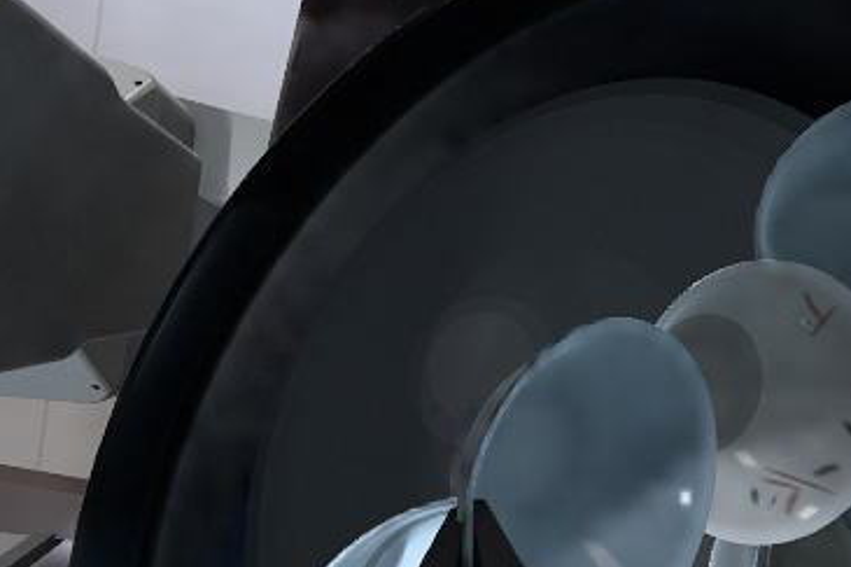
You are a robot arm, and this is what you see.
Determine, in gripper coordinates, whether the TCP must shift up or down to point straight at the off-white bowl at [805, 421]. down
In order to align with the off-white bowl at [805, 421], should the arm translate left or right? right
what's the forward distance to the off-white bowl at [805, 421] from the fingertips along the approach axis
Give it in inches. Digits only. 4.9
